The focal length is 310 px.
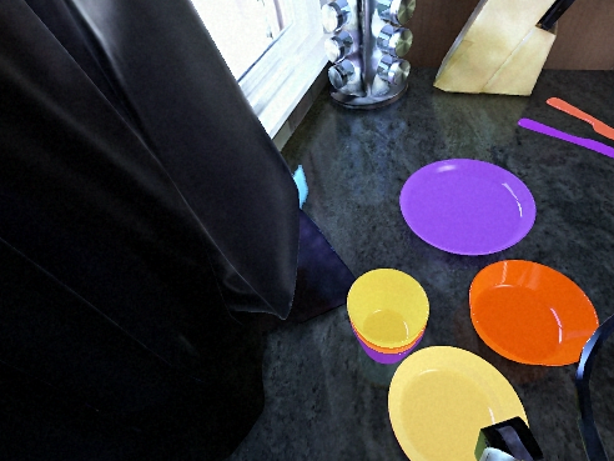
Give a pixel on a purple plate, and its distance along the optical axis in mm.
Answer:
(457, 190), 504 mm

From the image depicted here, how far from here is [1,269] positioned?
188mm

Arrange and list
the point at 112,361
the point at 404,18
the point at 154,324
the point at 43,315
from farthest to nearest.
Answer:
the point at 404,18 > the point at 154,324 > the point at 112,361 > the point at 43,315

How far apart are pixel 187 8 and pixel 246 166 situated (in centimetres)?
14.5

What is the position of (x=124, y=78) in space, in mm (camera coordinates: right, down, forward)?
(-134, -111, 220)

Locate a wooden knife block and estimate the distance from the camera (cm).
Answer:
[509,31], 53.7 cm

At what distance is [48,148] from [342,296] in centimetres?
35.5

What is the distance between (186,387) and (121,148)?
28.0 centimetres

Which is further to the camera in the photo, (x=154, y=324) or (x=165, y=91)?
(x=154, y=324)

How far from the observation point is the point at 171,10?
9.70 inches

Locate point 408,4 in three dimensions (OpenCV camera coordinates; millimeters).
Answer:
(173, -387, 527)

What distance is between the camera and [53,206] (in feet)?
0.765

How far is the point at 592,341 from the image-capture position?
0.145 m

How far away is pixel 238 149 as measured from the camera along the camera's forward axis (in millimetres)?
317

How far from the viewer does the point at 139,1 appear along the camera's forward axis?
0.717 ft

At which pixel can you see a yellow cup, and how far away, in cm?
(394,311), 37.0 cm

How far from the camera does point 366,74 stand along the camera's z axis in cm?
63.3

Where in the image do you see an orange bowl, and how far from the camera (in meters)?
(509,309), 0.383 meters

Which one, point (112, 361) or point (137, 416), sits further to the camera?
point (137, 416)

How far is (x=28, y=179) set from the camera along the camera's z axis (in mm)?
214

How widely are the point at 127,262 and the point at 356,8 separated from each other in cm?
56.0
